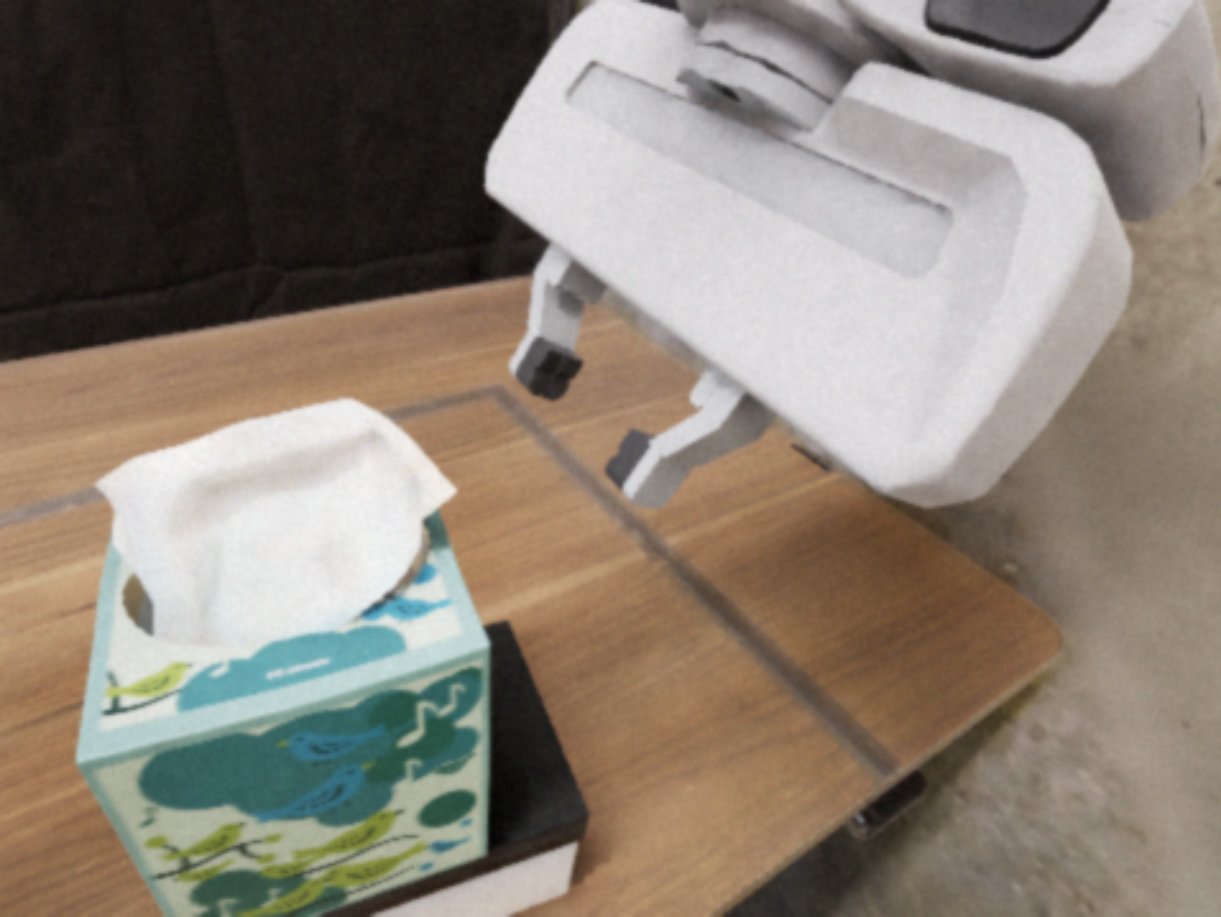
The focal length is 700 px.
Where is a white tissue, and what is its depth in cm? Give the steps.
Pixel: (351, 532)
Endpoints: (135, 572), (446, 477)
Apparent size = √((446 − 135)² + (572 − 477)²) = 325 px
Actual size ≈ 9.7 cm
Depth = focal length × actual size ÷ apparent size = 700 × 9.7 ÷ 325 = 20.9 cm
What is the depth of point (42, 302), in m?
0.70
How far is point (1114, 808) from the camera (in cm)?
53.1
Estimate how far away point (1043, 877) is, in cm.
59.4
